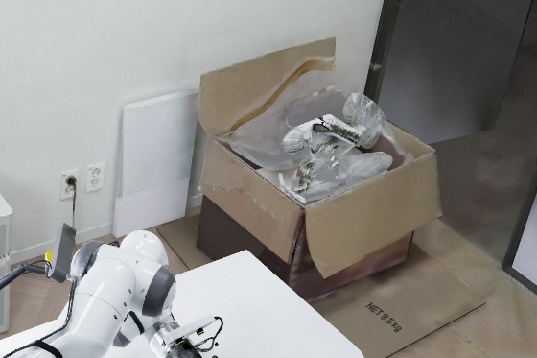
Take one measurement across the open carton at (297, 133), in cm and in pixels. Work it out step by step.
True span ≈ 92.9 cm
Endpoints: (274, 51), (342, 287)
Apparent span = √((342 - 274)² + (287 - 51)²) = 246 px
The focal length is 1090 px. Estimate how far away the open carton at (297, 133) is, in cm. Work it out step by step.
Depth = focal length · true span / apparent span = 1090 · 92.9 / 246 = 411.6 cm
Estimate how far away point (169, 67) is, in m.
4.11
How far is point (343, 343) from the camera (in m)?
2.85
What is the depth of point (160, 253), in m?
2.27
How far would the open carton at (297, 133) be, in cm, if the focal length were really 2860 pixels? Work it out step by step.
Depth = focal length · true span / apparent span = 2860 · 92.9 / 246 = 1080.1 cm
